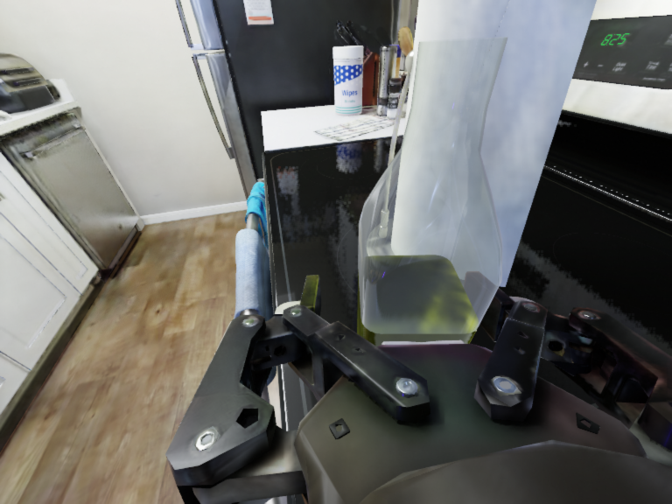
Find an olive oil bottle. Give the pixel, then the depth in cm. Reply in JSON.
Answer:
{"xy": [417, 223], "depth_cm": 9.1}

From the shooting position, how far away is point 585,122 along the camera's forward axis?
1.530ft

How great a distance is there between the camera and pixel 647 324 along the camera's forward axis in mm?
262

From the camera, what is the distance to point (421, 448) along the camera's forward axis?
60mm

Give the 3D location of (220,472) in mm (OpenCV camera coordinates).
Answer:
(-27, 51, 59)

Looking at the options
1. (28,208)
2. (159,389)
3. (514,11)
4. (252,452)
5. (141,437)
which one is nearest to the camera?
(252,452)

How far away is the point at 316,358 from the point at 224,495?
42 millimetres

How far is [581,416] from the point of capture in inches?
2.57

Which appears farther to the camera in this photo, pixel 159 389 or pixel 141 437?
pixel 159 389

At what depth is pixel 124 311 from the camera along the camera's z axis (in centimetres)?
146.6

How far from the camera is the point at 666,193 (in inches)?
15.14

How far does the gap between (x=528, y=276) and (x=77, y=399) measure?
166.8 cm

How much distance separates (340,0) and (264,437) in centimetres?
141.8

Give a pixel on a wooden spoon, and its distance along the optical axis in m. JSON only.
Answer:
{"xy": [403, 36], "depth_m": 0.779}

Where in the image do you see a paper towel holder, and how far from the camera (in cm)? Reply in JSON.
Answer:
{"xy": [409, 61], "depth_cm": 22.4}

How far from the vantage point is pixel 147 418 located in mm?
1040

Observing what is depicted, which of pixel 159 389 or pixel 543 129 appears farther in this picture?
pixel 159 389

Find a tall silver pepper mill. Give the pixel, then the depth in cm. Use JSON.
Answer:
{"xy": [386, 67], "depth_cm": 88.1}

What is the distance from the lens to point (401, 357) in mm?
87

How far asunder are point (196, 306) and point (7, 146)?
41.93 inches

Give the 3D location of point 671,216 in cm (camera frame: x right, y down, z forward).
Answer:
(48.7, -5.1, 37.6)

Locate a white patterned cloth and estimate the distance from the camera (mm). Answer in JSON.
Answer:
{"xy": [337, 129], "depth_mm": 847}
